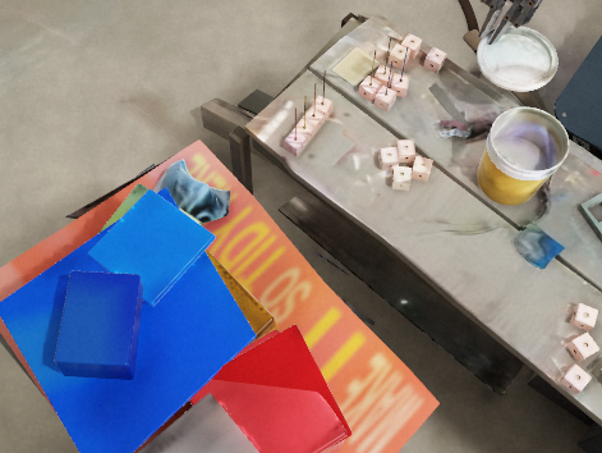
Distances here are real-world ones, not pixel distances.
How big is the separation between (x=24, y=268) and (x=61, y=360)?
29.8cm

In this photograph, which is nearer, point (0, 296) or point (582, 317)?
point (0, 296)

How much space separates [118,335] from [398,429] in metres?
0.399

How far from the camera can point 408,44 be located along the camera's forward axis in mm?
1453

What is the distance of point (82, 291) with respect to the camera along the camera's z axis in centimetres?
95.4

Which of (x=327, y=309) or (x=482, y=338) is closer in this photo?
(x=327, y=309)

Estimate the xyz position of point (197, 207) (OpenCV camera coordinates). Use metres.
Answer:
(-0.157, -0.028, 1.159)

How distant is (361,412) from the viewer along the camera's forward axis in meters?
1.072

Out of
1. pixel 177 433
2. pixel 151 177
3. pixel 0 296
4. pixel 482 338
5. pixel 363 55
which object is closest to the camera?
pixel 177 433

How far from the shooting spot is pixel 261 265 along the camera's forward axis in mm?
1166

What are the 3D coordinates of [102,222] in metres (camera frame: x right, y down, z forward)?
(-0.312, -0.007, 1.195)

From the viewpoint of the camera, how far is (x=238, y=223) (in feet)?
3.926

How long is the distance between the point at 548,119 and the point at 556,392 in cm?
79.2

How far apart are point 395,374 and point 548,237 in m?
0.409

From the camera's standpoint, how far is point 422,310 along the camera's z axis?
1764mm

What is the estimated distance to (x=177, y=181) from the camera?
3.824ft

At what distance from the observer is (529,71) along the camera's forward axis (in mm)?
1319

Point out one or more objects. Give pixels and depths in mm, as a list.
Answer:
- yellow pot (534, 145): 1349 mm
- small blue sheet (528, 239): 1324 mm
- white lid (519, 69): 1320 mm
